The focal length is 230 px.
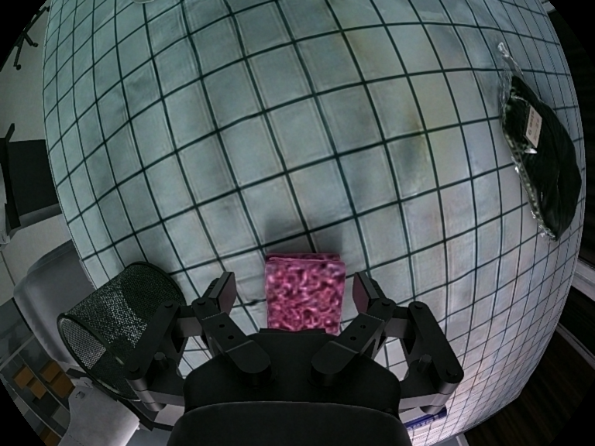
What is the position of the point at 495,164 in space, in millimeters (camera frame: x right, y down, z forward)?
(185, -55, 156)

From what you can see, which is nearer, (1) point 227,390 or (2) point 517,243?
(1) point 227,390

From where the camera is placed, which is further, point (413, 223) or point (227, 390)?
point (413, 223)

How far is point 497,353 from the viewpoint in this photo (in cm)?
22.9

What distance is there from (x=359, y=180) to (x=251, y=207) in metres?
0.084

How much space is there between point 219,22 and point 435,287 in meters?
0.306

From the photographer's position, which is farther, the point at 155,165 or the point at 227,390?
the point at 155,165

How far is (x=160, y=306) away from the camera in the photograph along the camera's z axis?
0.107 m

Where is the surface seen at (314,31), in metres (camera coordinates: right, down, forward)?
(0.013, -0.145, 0.133)

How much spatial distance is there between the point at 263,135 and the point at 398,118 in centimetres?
10.3

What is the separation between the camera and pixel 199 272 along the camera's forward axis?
18.9 centimetres

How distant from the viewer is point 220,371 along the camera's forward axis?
7.2 centimetres

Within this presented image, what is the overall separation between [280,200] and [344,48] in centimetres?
12.9

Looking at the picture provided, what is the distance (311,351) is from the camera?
0.280 feet

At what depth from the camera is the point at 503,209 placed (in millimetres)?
167

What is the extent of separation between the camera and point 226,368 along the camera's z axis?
0.242ft

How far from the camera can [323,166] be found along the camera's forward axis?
0.162 meters

